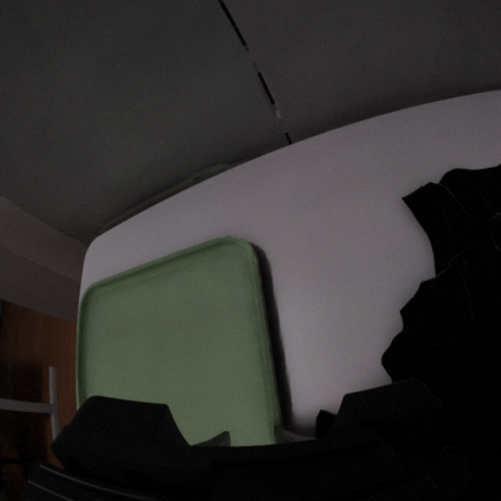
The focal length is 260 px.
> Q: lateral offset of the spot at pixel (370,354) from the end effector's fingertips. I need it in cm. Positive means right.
+8.7
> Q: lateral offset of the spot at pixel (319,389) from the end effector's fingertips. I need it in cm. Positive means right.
+5.1
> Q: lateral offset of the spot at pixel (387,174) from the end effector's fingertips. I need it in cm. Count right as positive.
+13.1
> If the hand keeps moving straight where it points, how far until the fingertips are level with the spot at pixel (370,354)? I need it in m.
0.037
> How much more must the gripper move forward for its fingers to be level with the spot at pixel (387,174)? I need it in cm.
10.7
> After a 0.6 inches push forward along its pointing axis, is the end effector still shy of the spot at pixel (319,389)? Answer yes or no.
Yes.
